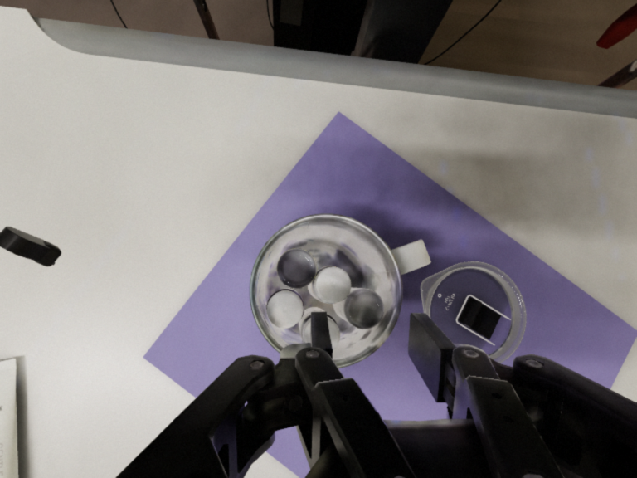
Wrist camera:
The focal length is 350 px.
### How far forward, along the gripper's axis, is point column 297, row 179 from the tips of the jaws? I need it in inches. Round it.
6in

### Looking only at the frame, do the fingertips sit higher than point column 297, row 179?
No

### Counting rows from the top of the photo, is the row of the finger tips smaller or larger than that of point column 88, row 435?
Smaller

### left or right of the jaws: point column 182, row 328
Left

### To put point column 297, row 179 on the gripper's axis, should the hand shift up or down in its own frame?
Up

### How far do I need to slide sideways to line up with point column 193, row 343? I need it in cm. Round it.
12cm left

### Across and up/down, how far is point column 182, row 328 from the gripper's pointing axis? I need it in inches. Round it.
5in left, 2in down

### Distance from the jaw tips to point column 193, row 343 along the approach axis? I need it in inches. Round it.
4in

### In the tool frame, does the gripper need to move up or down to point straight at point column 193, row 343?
Down

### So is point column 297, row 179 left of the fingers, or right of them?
Left

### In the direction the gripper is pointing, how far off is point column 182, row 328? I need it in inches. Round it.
4in

